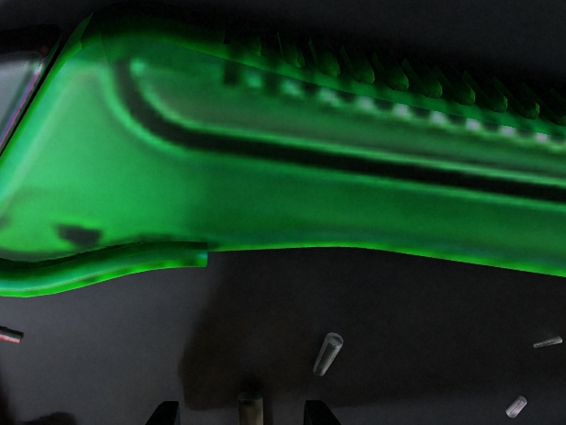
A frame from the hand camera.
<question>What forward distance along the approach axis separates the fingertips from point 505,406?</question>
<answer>Roughly 0.009 meters</answer>
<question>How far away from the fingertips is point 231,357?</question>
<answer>Roughly 0.012 meters</answer>
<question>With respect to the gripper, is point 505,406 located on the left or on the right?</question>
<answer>Right</answer>
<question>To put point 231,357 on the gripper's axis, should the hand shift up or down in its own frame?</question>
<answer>Up</answer>
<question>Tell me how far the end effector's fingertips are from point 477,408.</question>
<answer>Roughly 0.046 meters</answer>
